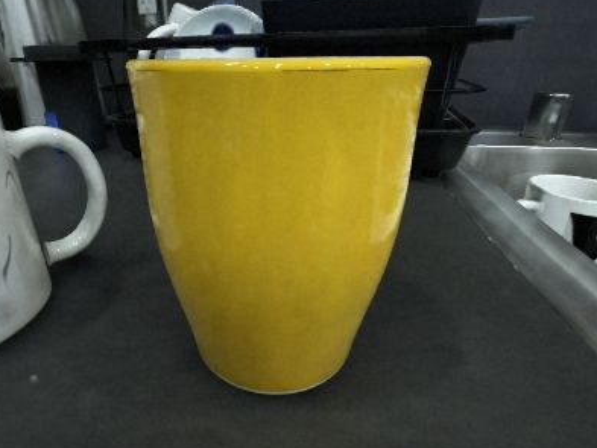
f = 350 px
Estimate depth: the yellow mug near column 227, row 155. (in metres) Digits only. 0.076
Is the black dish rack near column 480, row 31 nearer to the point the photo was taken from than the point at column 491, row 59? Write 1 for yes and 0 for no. 1
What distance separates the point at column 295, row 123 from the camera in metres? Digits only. 0.073
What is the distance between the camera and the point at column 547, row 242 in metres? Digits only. 0.238
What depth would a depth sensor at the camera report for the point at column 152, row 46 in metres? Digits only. 0.309
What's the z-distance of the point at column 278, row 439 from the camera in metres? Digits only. 0.112
